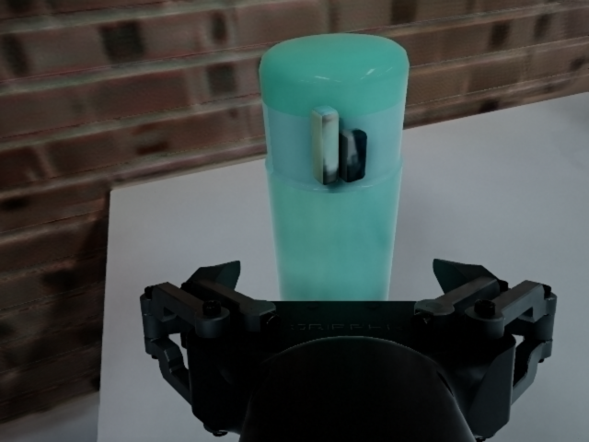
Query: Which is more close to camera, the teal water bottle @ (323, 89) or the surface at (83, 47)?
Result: The teal water bottle @ (323, 89).
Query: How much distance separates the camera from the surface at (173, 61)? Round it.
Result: 19 in.
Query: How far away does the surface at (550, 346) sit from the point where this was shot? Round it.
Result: 6 in.
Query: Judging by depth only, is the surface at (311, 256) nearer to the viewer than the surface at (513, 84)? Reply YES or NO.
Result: YES.
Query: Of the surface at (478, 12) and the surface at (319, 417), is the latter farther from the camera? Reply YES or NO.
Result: NO.
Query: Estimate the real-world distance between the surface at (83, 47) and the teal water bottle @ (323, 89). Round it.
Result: 16 in.
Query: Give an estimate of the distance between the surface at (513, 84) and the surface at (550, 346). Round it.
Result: 27 in.
